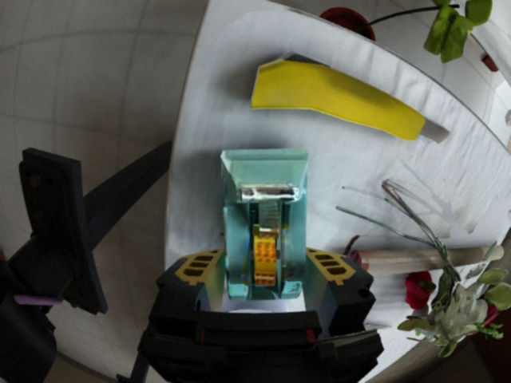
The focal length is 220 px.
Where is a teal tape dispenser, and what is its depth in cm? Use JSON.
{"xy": [272, 239], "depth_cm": 12.4}
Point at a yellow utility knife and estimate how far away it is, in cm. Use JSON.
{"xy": [287, 83], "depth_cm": 11.1}
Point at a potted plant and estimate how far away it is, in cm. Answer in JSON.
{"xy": [437, 41], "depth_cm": 12.7}
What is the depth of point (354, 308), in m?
0.086
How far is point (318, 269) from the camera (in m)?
0.115
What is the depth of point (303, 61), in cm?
10.6
